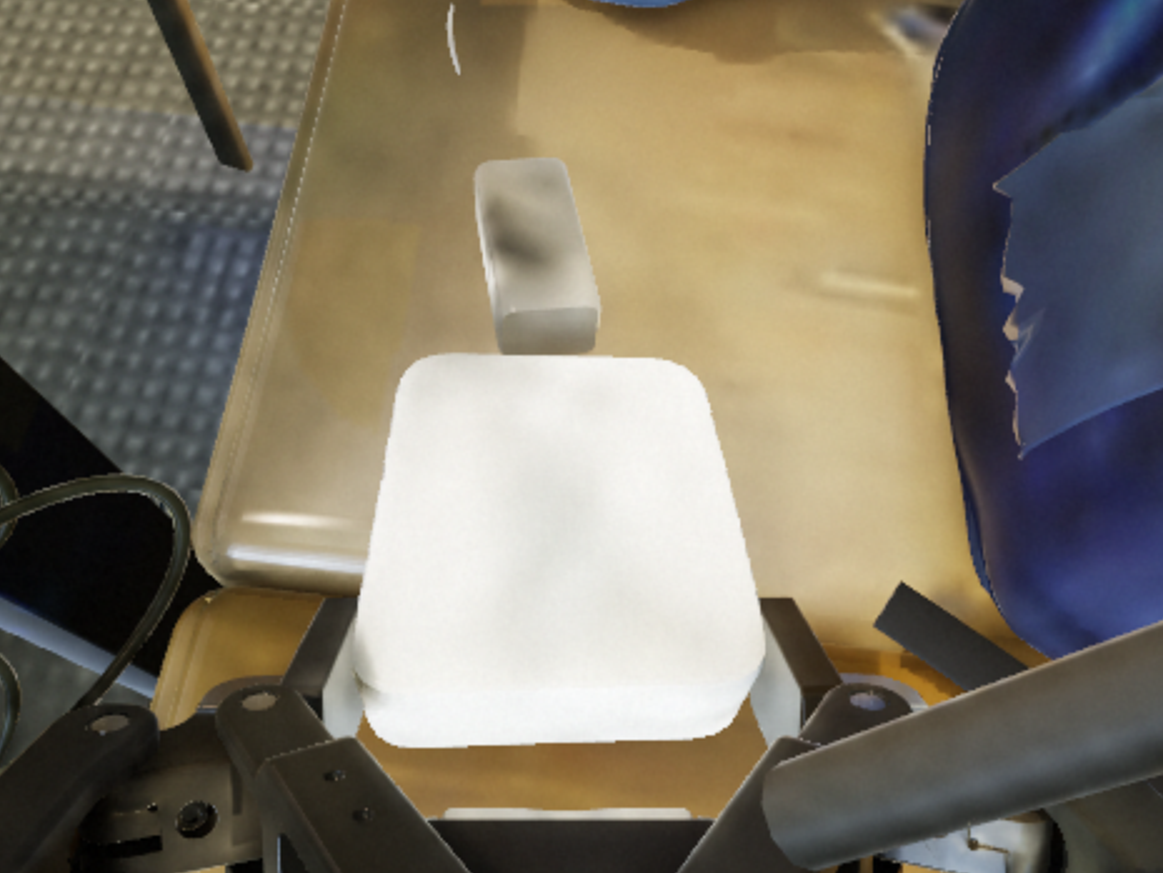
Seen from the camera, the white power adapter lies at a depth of 7.4 in.
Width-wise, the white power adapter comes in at 2.6 in.
